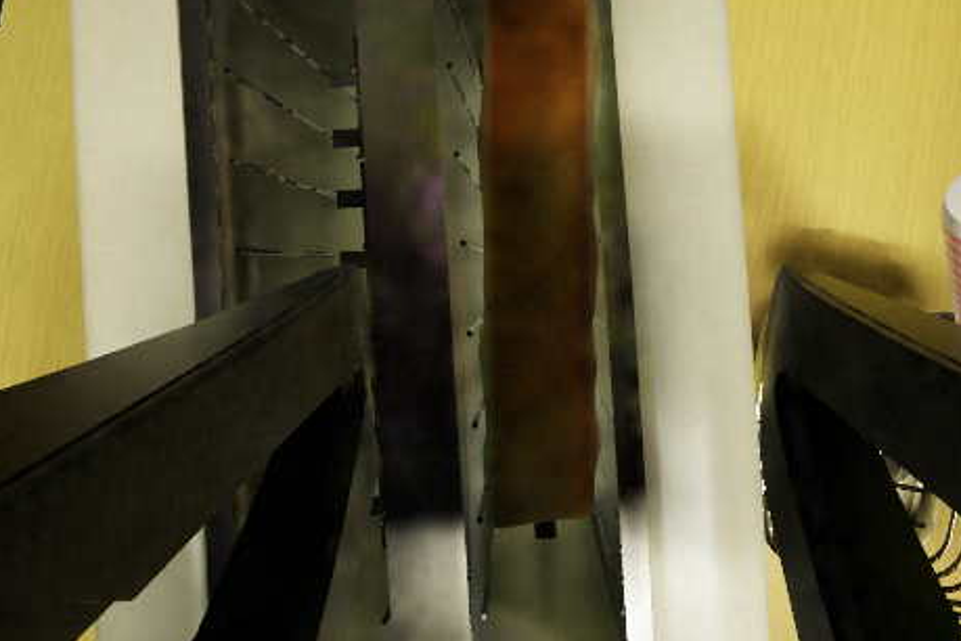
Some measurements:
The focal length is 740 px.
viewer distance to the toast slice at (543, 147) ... 10.5 cm
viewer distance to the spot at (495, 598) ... 17.4 cm
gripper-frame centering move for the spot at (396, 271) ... 2.9 cm left, 2.5 cm down
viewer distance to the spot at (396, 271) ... 13.8 cm
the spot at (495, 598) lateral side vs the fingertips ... left
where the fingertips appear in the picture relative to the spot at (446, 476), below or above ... above
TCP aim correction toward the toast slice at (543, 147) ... 0.2 cm left, 0.8 cm up
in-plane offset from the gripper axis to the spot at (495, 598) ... 1.2 cm left, 11.0 cm down
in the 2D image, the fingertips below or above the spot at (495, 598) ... above
